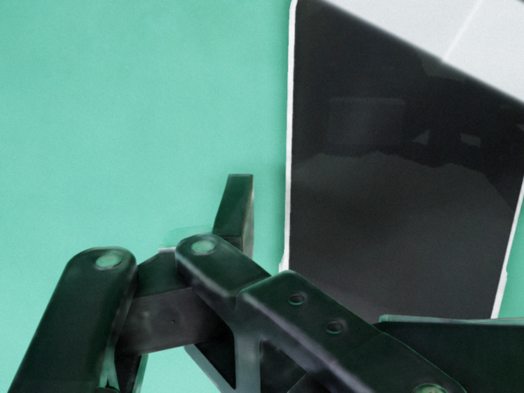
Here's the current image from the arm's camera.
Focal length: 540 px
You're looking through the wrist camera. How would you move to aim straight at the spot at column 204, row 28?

left: 5.7 centimetres, then up: 4.7 centimetres

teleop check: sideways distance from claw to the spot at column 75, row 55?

left: 9.5 centimetres

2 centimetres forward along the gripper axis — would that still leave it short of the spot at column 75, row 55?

no

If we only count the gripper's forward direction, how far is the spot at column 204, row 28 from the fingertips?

0.7 centimetres

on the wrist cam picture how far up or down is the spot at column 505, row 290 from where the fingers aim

down: 4.2 centimetres

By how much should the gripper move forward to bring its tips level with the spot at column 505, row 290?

0.5 centimetres

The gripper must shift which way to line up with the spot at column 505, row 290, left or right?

right

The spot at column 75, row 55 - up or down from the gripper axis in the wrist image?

up

